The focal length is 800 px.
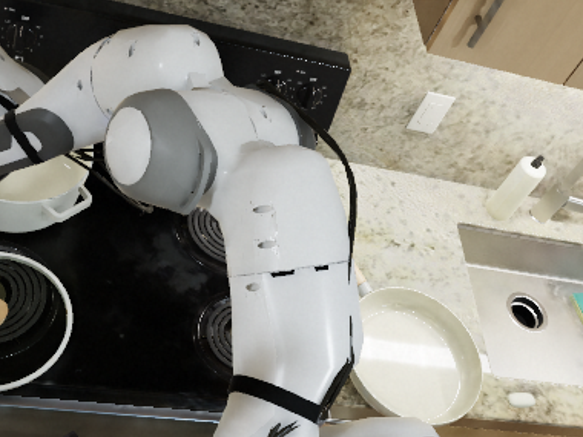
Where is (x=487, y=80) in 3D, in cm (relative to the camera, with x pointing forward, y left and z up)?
(171.7, -42.5, 30.0)

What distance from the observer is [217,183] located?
696 millimetres

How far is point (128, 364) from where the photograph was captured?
1.357 meters

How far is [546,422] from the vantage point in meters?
1.642

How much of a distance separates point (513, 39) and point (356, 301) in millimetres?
712

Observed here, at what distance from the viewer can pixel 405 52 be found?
1.642 m

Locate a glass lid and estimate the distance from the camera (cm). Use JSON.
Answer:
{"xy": [16, 316], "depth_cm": 131.8}

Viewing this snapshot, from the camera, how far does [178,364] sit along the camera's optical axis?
1.387 metres

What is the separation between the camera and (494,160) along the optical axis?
1930mm

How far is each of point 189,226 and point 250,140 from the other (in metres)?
0.841

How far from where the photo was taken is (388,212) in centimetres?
184.9

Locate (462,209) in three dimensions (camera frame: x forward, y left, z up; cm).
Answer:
(193.6, -41.2, 2.4)

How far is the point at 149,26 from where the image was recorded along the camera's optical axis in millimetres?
803

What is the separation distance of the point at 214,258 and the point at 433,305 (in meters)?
0.474

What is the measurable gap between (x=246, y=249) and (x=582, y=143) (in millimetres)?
1442

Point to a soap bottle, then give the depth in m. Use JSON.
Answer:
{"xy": [496, 209], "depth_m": 1.928}
